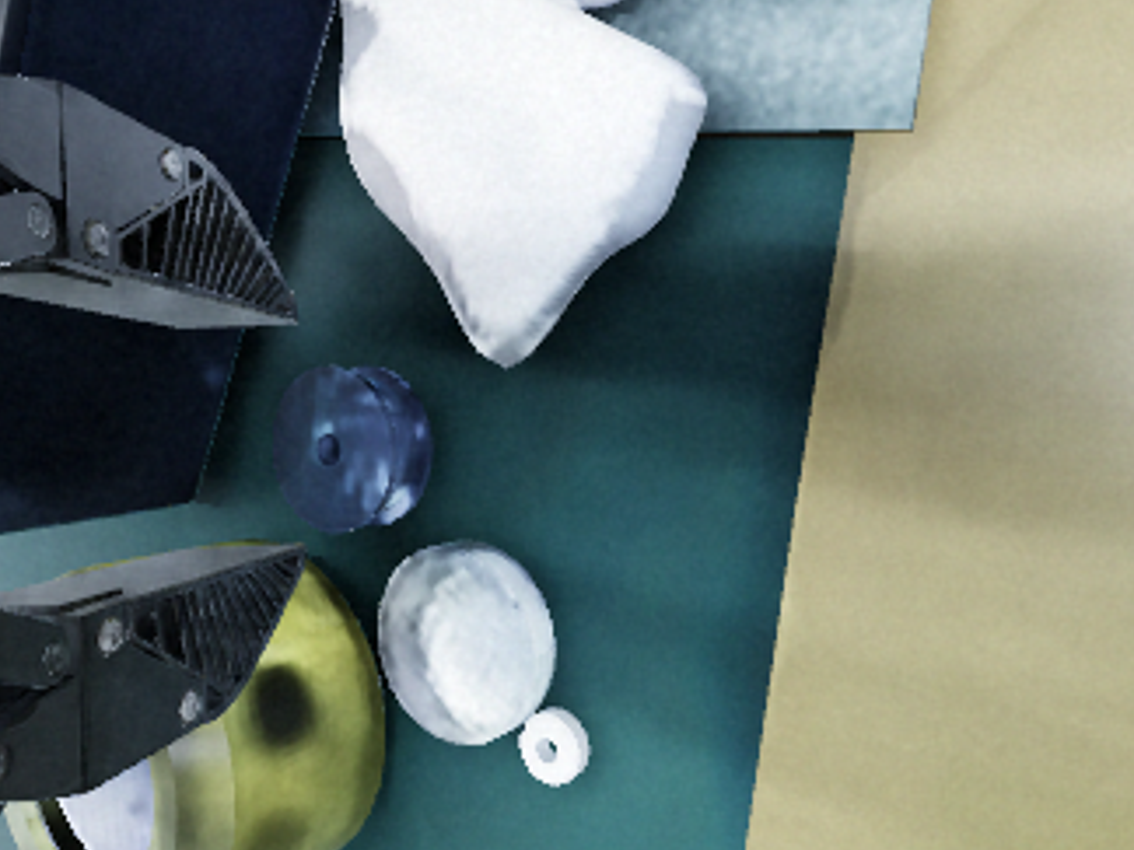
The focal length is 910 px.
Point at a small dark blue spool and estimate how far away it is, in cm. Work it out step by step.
Pixel: (355, 452)
Edge pixels: (353, 368), (353, 528)
Size in the image = 528 − 368 = 160 px
Actual size ≈ 3.8 cm
Depth = focal length × actual size ÷ size in the image = 910 × 3.8 ÷ 160 = 21.6 cm
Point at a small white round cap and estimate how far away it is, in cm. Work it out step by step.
Pixel: (474, 652)
Edge pixels: (420, 549), (510, 730)
Size in the image = √((510 − 420)² + (730 − 549)²) = 202 px
Actual size ≈ 4.6 cm
Depth = focal length × actual size ÷ size in the image = 910 × 4.6 ÷ 202 = 20.7 cm
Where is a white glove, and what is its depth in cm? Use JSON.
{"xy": [544, 141], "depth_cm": 17.3}
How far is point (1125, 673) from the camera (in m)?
0.145
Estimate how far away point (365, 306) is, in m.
0.230
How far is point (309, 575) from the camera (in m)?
0.233
